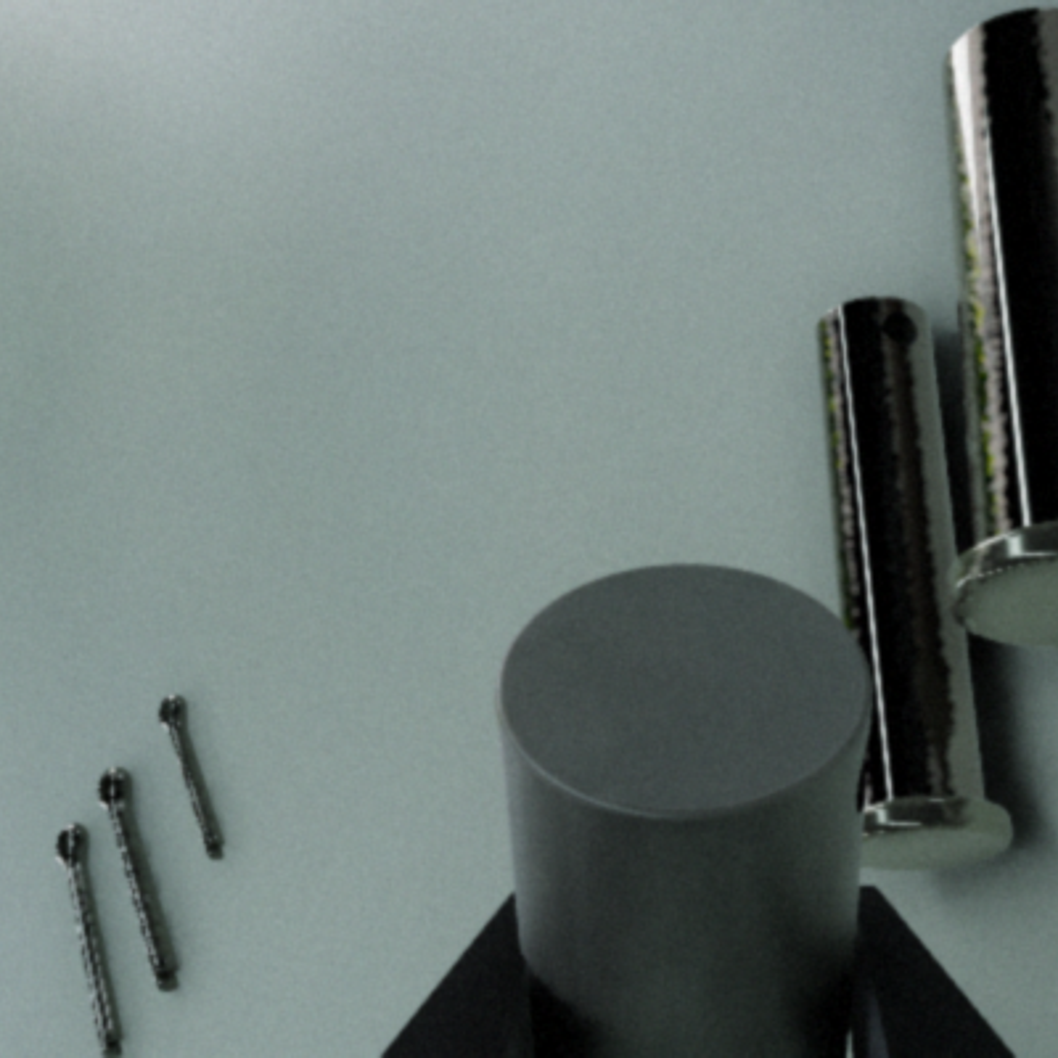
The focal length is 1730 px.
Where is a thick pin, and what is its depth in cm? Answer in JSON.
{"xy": [644, 739], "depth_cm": 8.6}
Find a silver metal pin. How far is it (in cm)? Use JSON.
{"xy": [1043, 83], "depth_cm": 17.9}
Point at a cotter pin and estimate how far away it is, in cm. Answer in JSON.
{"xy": [189, 760], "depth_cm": 31.4}
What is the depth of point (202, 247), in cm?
36.7
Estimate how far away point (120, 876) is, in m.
0.328
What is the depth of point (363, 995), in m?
0.261
